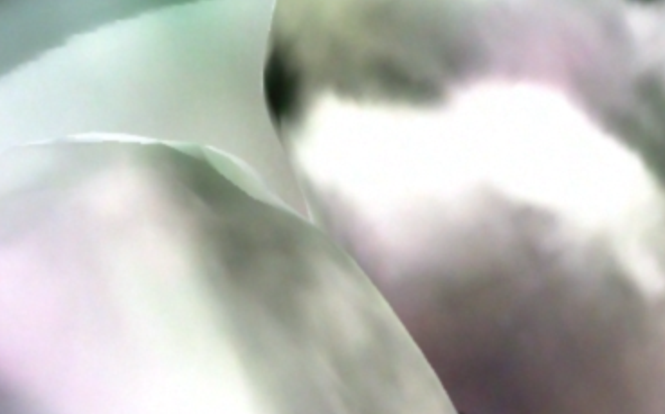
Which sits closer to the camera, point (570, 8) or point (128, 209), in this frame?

Point (128, 209).

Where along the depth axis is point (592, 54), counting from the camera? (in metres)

0.146 m.

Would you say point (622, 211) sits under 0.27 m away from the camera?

Yes.

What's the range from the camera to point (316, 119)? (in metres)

0.151 m.

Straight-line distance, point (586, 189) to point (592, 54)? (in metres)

0.016 m.

